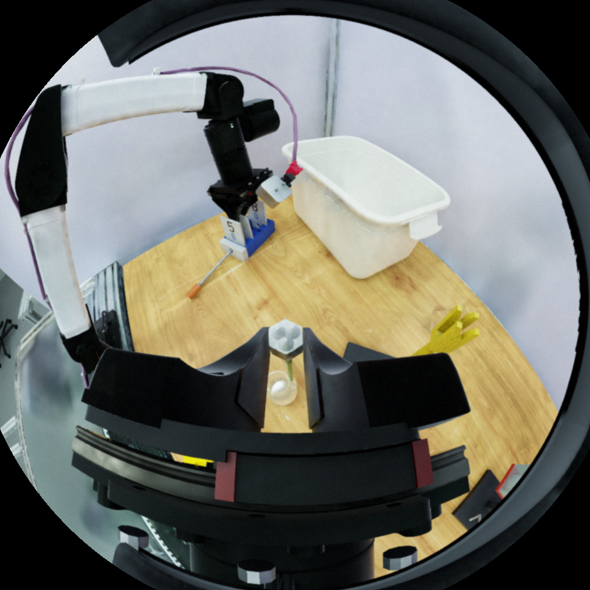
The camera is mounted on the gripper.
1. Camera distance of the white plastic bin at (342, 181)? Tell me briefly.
That's 58.2 centimetres.
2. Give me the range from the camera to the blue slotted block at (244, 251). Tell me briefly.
The depth is 46.1 centimetres.
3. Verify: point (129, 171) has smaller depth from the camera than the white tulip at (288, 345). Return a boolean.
false
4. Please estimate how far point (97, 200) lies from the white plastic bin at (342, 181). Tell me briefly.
My estimate is 65.0 centimetres.
